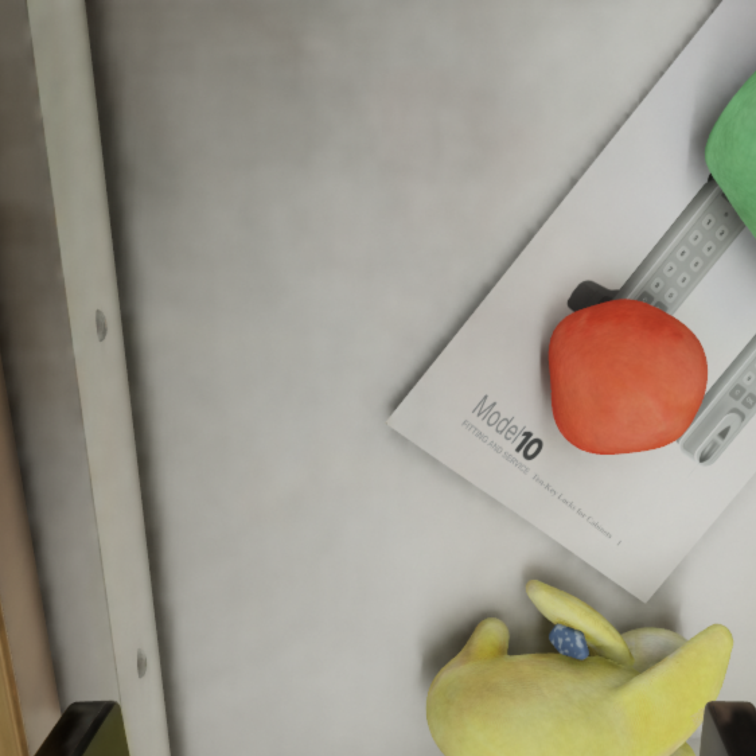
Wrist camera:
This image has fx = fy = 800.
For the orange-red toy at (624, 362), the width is 5.2 cm.
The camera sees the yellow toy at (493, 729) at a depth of 28.5 cm.
